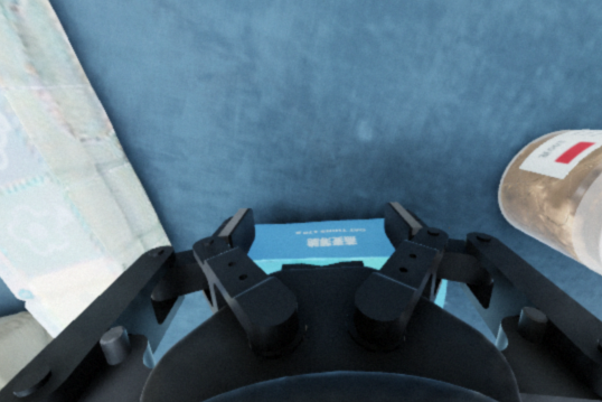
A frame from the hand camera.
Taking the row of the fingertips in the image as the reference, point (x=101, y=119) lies above it.
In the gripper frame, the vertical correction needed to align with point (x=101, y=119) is 62 mm up.
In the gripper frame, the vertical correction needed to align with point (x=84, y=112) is 67 mm up.
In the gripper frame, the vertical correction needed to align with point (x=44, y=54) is 98 mm up.
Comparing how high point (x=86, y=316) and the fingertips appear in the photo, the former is lower.
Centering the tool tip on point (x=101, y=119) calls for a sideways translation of 143 mm left.
